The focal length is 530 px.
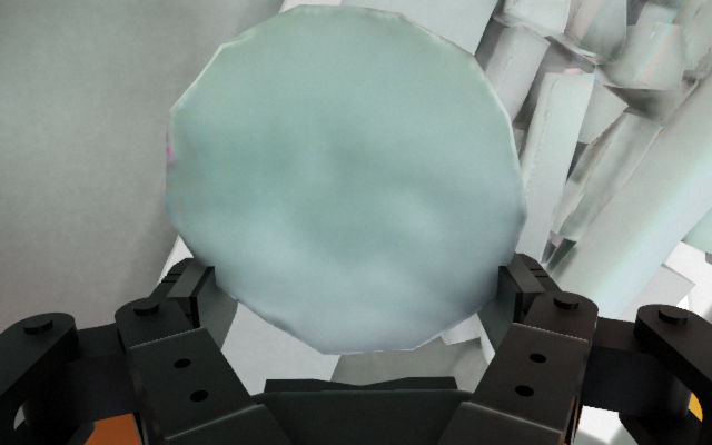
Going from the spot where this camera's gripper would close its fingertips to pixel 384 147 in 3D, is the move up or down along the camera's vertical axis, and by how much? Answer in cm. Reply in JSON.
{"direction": "up", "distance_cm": 3.1}

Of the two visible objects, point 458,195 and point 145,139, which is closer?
point 458,195

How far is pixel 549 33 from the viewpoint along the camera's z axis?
24.1 centimetres

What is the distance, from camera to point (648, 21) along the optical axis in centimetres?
25.6

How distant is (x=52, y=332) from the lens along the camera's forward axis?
3.89 inches

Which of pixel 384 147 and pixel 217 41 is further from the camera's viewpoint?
pixel 217 41

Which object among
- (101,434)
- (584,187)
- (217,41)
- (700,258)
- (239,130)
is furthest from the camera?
(101,434)

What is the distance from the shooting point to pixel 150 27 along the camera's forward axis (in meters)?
0.238

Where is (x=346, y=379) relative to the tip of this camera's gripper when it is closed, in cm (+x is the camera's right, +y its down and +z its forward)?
(-0.5, 7.8, 15.7)

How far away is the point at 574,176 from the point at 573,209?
0.068 ft

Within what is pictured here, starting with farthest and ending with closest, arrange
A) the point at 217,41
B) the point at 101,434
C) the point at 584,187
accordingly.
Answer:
the point at 101,434 > the point at 584,187 > the point at 217,41

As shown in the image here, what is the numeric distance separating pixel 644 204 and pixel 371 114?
0.533ft

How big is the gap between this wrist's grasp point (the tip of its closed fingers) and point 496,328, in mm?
43

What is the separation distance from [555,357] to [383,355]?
233 mm

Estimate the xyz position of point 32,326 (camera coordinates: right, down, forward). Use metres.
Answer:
(-0.059, 0.019, 0.098)

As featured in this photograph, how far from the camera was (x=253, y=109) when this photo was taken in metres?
0.120

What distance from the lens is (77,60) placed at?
0.788ft

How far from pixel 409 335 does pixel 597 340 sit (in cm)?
4.4

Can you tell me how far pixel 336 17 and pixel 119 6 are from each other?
0.539 ft

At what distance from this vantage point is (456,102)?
119mm

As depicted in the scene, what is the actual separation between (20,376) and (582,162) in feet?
0.856

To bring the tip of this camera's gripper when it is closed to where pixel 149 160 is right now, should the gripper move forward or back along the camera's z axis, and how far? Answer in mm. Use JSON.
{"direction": "forward", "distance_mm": 101}

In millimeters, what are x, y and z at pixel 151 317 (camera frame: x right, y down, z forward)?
(-40, 18, 104)

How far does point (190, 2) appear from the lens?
236 millimetres

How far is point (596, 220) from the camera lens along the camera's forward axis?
0.815 feet

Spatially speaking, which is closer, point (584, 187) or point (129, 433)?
point (584, 187)

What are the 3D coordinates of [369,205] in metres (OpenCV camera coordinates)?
(0.003, -0.004, 0.125)
